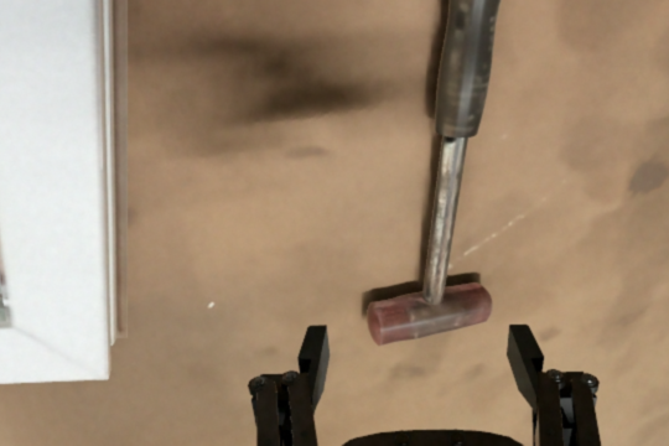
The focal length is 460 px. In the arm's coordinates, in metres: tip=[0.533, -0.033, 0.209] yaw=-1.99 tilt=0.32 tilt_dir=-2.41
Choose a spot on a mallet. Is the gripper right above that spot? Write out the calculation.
Mallet: at (467, 92)
Spot straight below the gripper: (348, 193)
Gap right in the image ≈ 0.062 m
Gap up in the image ≈ 0.066 m
Image right, in the arm's axes = (cos(yaw), sin(yaw)) = (cos(-1.99), sin(-1.99)) = (-0.407, -0.913)
Image up, in the arm's axes = (-sin(yaw), cos(yaw)) = (0.913, -0.407)
Move = gap right * image right + gap up * image up = 0.062 * (-0.407, -0.913) + 0.066 * (0.913, -0.407) = (0.035, -0.083) m
Target = tip + move = (0.533, -0.033) + (0.035, -0.083) = (0.568, -0.116) m
Distance to move = sqrt(0.035^2 + (-0.083)^2) = 0.090 m
Lined up (within 0.02 m)? 0.090 >= 0.02, so no
